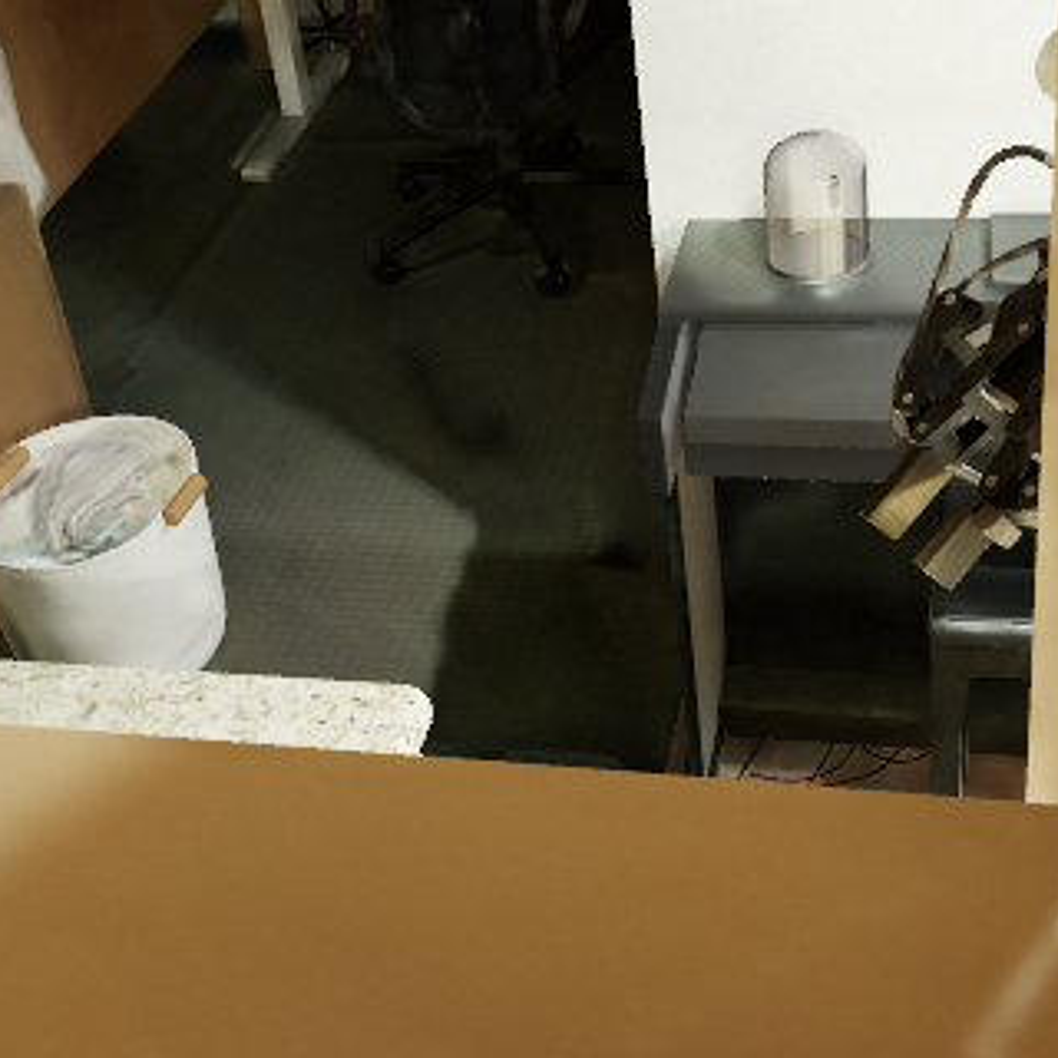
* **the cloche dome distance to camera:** 2.37m
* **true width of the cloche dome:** 0.13m
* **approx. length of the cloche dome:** 0.18m
